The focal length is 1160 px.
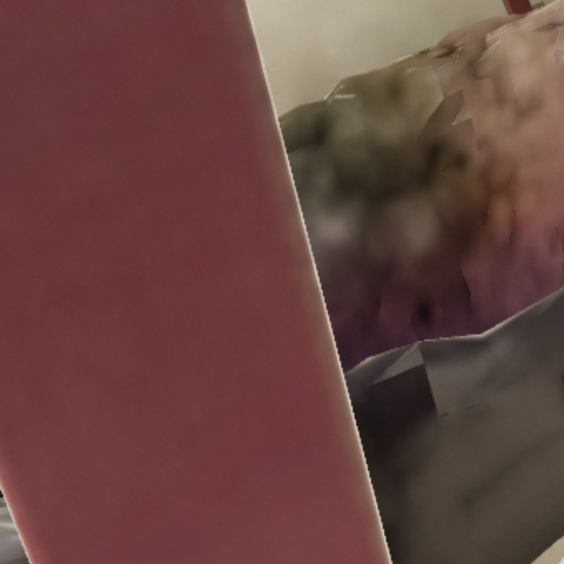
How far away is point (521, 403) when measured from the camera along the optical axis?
0.18m

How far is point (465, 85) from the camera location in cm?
45.5

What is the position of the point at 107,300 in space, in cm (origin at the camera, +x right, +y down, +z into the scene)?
(-1.7, 0.2, 11.6)

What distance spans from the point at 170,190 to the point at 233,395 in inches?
0.88

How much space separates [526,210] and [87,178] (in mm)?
375

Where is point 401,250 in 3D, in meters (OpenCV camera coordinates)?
(0.048, -0.013, 0.461)

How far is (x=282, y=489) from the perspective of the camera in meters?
0.12

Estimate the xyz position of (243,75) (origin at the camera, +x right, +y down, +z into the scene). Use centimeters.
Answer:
(-0.4, -2.0, 11.2)

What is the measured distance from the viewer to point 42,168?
112 millimetres

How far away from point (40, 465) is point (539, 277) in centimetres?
38.0

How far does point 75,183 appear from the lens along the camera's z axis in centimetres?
11.2

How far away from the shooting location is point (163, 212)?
0.11m

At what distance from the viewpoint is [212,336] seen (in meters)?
0.12

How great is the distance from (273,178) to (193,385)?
2.3cm

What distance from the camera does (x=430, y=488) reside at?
0.592 ft

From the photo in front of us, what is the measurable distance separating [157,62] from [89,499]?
1.79 inches

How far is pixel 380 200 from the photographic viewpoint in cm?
46.5
